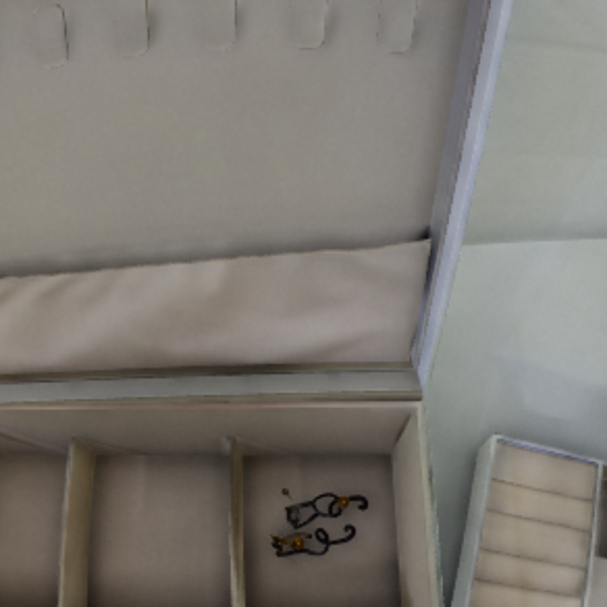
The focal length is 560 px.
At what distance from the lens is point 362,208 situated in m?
0.19

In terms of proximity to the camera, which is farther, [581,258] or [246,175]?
[581,258]

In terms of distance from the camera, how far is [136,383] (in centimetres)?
21.7

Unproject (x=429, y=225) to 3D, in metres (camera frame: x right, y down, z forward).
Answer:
(0.044, -0.029, 0.198)

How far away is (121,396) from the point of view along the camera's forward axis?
0.21m

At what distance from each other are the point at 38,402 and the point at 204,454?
0.275 feet

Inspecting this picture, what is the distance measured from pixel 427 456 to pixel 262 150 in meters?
0.13

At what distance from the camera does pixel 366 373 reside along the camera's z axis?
221mm

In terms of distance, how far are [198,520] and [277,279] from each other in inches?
4.79

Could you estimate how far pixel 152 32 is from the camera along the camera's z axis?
0.15 m

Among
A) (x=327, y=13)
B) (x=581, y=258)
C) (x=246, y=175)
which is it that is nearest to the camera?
(x=327, y=13)

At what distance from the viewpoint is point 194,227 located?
19.6cm

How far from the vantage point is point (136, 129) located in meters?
0.17

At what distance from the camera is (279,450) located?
0.25 m

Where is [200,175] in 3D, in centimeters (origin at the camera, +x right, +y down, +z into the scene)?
(-3.5, -4.3, 18.4)

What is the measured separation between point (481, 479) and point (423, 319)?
92 mm

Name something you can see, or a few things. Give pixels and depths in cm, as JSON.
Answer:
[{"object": "jewelry tray", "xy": [522, 605], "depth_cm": 20.6}, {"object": "jewelry box", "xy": [38, 140], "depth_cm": 17.1}]

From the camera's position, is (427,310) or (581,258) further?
(581,258)
